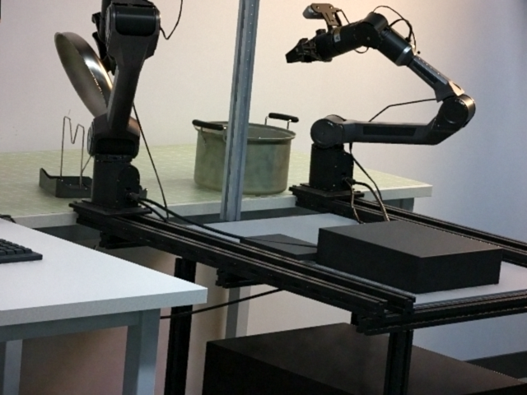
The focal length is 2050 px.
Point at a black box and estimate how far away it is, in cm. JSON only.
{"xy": [441, 255], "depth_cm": 368.1}
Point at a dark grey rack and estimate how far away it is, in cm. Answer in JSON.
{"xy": [61, 188], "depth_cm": 415.6}
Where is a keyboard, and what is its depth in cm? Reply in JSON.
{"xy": [20, 252], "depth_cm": 358.4}
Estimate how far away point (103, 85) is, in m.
4.124
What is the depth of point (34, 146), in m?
4.709
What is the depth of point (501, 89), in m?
5.774
